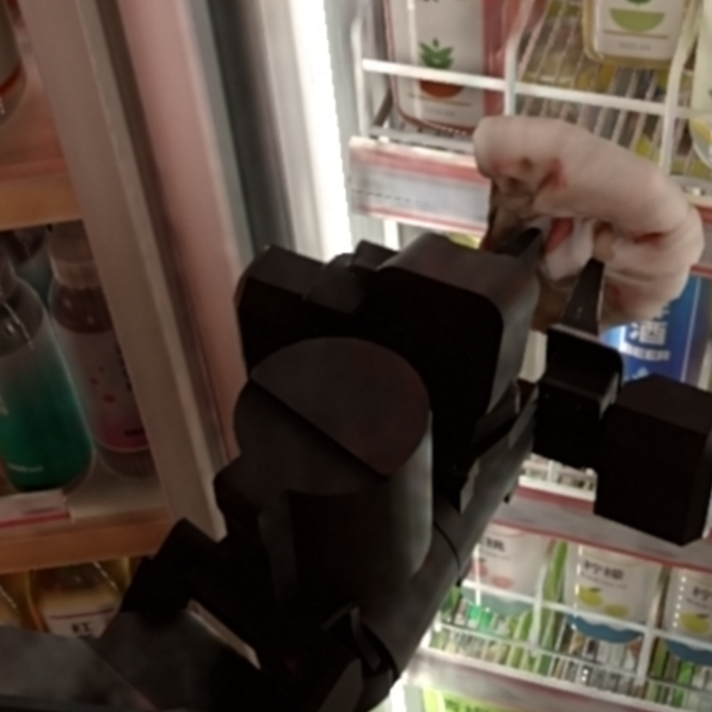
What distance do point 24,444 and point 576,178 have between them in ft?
1.625

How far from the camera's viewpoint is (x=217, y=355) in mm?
837

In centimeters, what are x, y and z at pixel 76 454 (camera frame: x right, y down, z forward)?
(-17.7, 6.3, 104.3)

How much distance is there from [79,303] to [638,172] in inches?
16.86

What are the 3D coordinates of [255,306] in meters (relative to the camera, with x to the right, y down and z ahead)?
(-0.037, -0.018, 0.611)

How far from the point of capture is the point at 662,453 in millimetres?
559

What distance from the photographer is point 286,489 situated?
1.512 feet

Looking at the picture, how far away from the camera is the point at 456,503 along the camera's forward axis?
21.70 inches

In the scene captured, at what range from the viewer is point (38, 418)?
3.268 feet

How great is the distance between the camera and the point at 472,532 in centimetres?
56.1

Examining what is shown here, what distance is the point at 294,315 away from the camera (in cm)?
60.5

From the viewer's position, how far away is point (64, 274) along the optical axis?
36.59 inches

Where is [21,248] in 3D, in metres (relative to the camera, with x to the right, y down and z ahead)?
(-0.200, -0.064, 0.987)

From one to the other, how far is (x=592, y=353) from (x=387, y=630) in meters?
0.129

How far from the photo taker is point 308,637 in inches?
19.34
